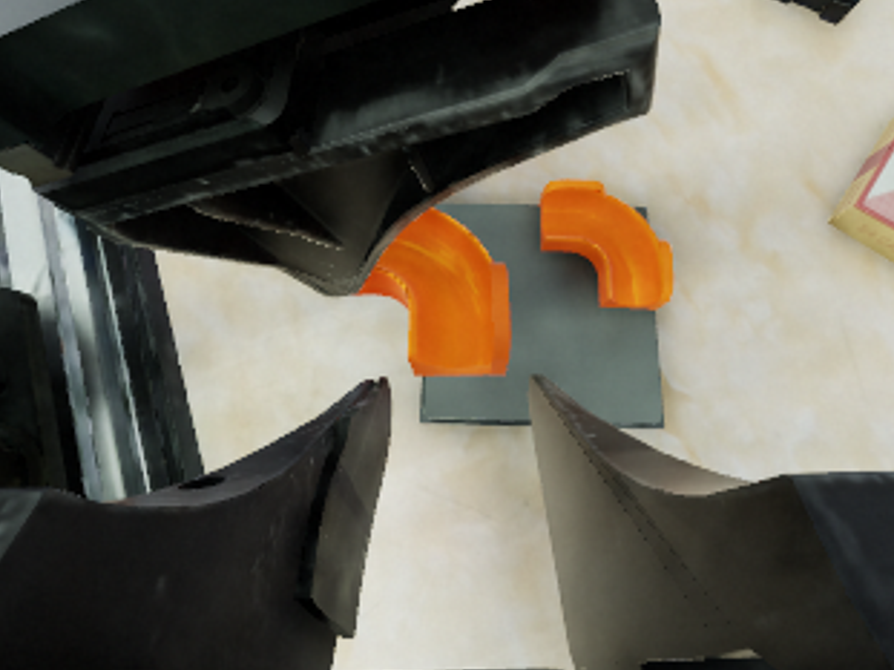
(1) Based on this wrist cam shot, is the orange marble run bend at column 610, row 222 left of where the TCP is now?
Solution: No.
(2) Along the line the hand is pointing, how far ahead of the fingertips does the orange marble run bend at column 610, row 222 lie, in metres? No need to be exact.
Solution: 0.12m.
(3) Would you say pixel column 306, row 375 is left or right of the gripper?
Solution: Left.
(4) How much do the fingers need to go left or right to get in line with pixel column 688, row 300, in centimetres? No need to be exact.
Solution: Right by 13cm.
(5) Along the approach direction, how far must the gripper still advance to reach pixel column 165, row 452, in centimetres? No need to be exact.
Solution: 3cm.
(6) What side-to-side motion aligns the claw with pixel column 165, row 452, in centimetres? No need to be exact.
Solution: Left by 17cm.
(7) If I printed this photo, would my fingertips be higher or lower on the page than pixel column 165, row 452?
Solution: Higher.
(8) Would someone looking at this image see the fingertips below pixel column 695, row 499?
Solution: No.
